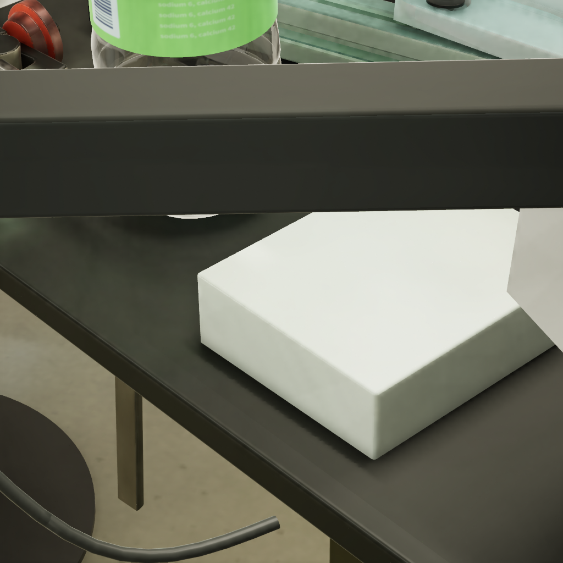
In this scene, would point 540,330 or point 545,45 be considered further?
point 545,45

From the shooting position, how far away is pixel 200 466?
178.5 cm

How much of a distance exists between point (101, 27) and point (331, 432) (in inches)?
6.61

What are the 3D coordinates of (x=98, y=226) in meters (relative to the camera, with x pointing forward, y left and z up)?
(0.671, 0.068, 0.020)

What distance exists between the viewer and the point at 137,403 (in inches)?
40.45

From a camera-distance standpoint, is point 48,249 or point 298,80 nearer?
point 298,80

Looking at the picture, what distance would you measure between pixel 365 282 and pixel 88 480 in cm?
120.5

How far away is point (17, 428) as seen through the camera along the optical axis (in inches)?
71.39

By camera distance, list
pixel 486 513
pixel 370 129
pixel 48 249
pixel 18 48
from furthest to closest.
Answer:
pixel 18 48, pixel 48 249, pixel 486 513, pixel 370 129

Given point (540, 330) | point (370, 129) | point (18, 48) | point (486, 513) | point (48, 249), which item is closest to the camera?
point (370, 129)

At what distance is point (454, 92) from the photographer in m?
0.363

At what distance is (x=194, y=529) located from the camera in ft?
5.620

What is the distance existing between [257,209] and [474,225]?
0.826 ft

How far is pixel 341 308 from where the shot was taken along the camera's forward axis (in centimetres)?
57.8

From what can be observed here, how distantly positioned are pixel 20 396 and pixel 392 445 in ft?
4.428

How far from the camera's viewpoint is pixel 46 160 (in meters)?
0.366

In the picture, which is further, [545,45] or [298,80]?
[545,45]

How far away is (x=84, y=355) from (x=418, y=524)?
1416 millimetres

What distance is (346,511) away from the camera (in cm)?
54.2

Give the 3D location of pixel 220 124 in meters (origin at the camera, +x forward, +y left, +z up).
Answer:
(0.360, 0.012, 0.031)

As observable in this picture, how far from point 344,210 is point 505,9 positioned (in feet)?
1.157

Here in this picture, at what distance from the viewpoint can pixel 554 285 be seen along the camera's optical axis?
1.537 ft

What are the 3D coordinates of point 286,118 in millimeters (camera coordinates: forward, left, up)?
(359, -1, 33)
